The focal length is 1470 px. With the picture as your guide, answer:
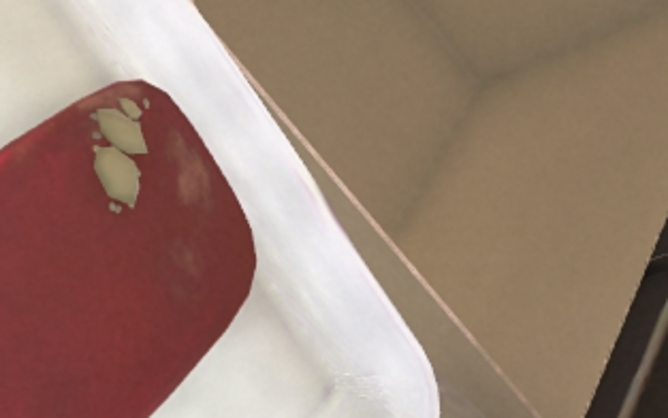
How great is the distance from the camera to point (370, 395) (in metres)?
0.350

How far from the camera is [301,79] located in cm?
61.6

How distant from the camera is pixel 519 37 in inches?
27.00

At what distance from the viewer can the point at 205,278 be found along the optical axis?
31.4cm

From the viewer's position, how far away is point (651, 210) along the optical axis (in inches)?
20.04

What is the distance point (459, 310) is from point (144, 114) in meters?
0.240

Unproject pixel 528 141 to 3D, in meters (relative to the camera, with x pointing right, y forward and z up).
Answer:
(0.081, 0.620, 0.028)

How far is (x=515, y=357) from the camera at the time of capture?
481 millimetres

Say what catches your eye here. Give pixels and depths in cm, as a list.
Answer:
- red spatula (52, 359): 27.6 cm

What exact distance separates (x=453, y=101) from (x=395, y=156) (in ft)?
0.196

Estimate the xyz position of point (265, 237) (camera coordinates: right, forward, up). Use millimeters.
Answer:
(-16, 338, -7)

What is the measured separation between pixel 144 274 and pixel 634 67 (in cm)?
36.5

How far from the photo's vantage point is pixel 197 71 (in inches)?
13.32

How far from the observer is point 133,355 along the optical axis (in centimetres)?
29.1
